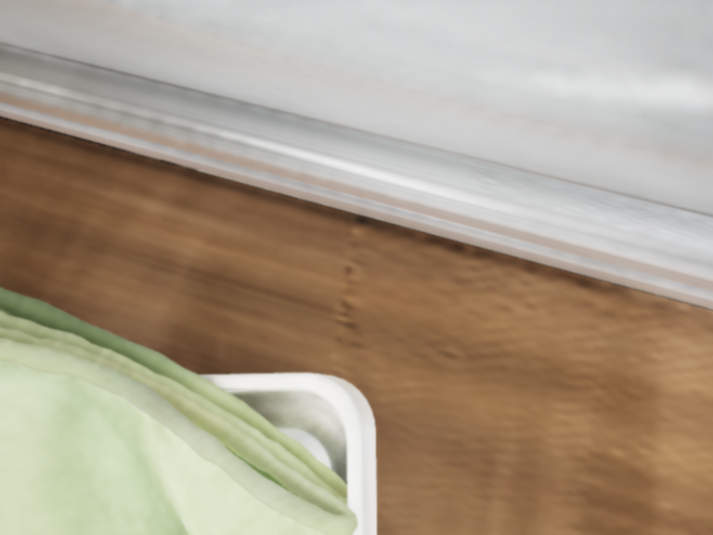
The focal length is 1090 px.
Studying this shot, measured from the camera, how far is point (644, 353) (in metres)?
0.193

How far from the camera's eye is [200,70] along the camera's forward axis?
0.510ft

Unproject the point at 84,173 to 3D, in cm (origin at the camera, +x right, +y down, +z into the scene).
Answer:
(-5.6, -1.9, 22.3)

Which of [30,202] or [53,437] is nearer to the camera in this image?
[53,437]

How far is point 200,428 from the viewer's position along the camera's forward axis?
128mm

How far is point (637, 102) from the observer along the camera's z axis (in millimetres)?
117

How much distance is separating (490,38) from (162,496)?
0.069m

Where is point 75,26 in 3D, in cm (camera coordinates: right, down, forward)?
(-3.8, -3.3, 14.9)

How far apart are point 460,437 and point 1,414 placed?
95 millimetres

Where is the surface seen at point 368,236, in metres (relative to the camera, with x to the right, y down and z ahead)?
(0.002, -0.006, 0.207)

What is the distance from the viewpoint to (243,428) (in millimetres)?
132

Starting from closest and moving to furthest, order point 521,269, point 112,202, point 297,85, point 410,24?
point 410,24
point 297,85
point 521,269
point 112,202

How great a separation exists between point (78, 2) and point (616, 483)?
4.78 inches

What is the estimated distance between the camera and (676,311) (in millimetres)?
192

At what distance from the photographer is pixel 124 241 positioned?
0.219 metres

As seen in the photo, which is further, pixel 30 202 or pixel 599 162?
pixel 30 202

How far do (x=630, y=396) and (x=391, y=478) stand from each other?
0.046 m

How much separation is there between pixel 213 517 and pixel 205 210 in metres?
0.096

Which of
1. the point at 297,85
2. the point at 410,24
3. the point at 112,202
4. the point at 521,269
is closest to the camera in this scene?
the point at 410,24

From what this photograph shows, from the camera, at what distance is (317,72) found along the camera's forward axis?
0.133 meters

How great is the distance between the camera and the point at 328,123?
17.2cm

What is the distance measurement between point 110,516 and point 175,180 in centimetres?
9.6

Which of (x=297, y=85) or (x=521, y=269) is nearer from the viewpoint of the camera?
(x=297, y=85)
